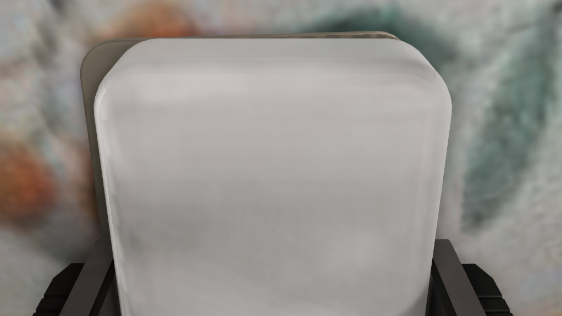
What's the length of the vector from the white rectangular block located at [288, 231] to the spot at [50, 187] (millimetres)? 55 mm.
distance from camera to the white rectangular block located at [288, 231] (millimetres)? 105 mm.
How far is the spot at [212, 22] from where the picture was taken (millimetres)? 113 mm.
